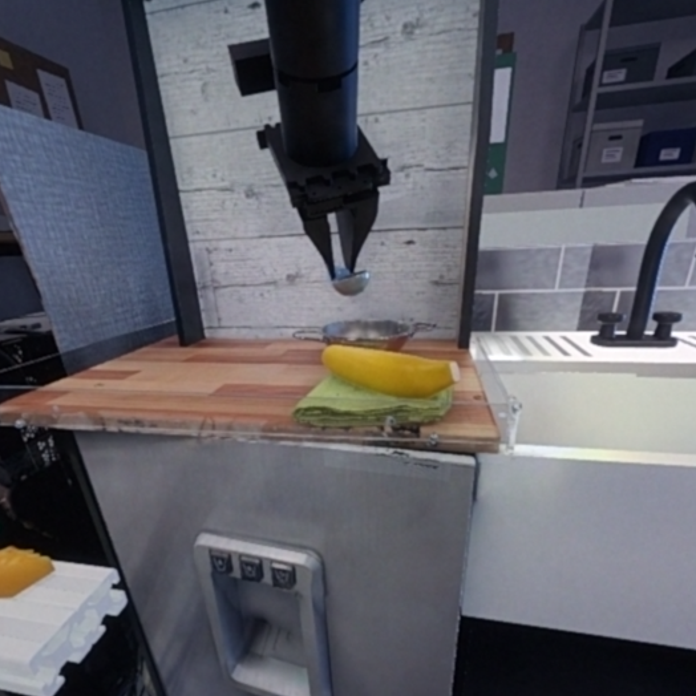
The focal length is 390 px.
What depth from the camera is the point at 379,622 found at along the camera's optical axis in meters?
0.265

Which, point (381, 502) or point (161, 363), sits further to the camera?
point (161, 363)

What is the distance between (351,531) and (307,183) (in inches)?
10.09

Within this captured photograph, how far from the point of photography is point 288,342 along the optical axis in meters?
0.479

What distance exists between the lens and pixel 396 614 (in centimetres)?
25.8

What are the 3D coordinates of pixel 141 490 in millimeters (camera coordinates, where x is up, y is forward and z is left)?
(-123, 303, 173)

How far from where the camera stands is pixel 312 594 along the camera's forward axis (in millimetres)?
263

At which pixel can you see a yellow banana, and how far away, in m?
[400,379], 0.254 m

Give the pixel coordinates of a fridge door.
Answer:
(300, 566)

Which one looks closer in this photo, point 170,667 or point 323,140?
point 323,140

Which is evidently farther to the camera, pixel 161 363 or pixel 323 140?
pixel 161 363

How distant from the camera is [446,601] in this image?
24.2 cm

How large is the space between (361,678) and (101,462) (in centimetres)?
28.5

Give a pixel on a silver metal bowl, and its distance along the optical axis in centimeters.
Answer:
(387, 331), 43.1 centimeters

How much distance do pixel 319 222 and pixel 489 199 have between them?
81.6 centimetres

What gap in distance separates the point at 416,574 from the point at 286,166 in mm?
311

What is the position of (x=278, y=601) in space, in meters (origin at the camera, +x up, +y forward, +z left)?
(-0.231, 0.313, 0.063)

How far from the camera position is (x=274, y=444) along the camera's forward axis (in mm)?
251

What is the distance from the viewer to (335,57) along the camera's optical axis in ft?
0.863

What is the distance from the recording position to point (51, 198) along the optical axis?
426 millimetres
